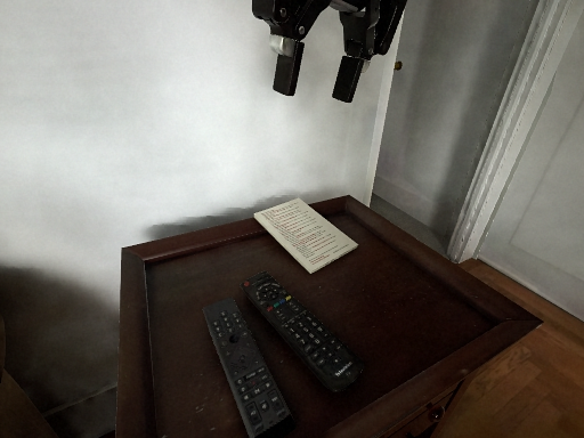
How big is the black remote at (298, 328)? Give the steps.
Real size ≈ 20.7 cm
Opposite edges: (248, 278), (353, 383)
Size in the image = sqrt((353 - 248)^2 + (383 - 278)^2) = 148 px
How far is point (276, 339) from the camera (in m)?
0.37
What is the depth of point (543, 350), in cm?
107.8
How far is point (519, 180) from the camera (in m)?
1.28
